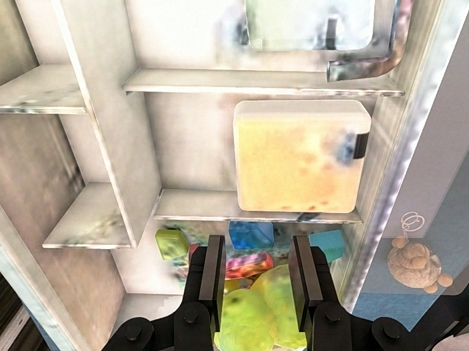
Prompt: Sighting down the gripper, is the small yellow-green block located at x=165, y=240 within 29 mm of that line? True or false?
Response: false

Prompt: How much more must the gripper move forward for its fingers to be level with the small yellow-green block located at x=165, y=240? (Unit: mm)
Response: 25

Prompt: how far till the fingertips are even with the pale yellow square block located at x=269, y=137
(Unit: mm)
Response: 11

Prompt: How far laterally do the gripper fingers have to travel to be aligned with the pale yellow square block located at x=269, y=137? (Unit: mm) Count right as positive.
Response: 3

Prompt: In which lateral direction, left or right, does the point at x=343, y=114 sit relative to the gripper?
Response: right

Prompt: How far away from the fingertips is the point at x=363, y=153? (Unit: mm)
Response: 64

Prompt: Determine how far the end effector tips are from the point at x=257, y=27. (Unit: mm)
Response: 93

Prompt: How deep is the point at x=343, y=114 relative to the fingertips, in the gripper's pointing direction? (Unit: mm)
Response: 13

